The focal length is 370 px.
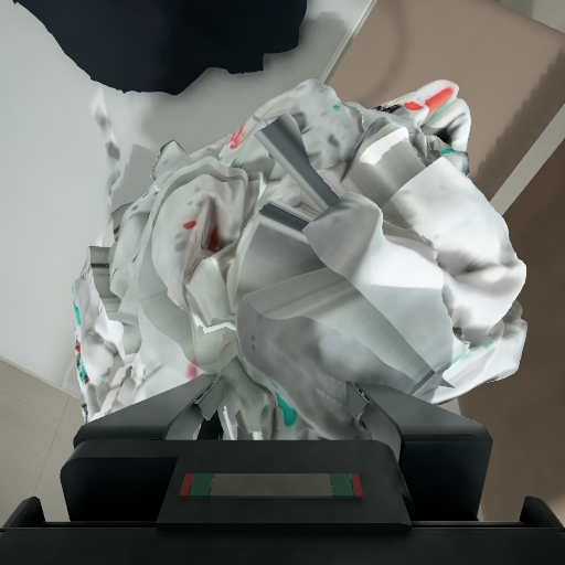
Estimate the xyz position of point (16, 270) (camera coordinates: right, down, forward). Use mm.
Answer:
(-377, -16, 531)

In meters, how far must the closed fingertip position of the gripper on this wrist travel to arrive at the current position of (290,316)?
0.06

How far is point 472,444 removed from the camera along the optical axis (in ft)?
0.27

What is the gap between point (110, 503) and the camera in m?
0.08

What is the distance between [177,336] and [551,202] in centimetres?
52.7

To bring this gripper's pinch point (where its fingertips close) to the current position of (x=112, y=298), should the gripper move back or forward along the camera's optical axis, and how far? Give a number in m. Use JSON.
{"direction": "forward", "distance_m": 0.066}

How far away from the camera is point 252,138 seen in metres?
0.20

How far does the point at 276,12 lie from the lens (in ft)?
0.94

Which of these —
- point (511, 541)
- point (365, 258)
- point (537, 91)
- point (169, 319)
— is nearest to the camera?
point (511, 541)

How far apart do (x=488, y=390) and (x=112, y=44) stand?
52.7cm

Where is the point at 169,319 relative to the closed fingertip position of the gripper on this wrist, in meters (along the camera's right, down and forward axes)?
(-0.049, -0.027, 0.001)

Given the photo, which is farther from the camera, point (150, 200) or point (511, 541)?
point (150, 200)

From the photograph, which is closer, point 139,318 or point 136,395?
point 139,318

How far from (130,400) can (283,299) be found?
0.14 metres

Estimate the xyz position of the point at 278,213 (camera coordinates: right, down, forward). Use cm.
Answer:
(-0.1, -2.4, 12.8)

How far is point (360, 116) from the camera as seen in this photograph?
17.3cm

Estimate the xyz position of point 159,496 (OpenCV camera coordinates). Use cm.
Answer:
(-2.6, 4.5, 8.0)

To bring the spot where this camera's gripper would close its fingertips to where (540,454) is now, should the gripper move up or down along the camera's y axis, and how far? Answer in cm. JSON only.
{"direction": "down", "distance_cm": 11.7}

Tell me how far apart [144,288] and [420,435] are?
15.5 cm

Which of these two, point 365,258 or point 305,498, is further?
point 365,258

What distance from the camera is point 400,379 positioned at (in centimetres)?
11.7

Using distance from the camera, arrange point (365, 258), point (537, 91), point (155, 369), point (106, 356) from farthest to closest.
1. point (537, 91)
2. point (106, 356)
3. point (155, 369)
4. point (365, 258)

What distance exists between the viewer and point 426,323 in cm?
10.7

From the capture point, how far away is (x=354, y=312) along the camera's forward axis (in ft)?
0.41

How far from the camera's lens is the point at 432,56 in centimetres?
55.0

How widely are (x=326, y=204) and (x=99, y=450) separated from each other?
10.5 centimetres
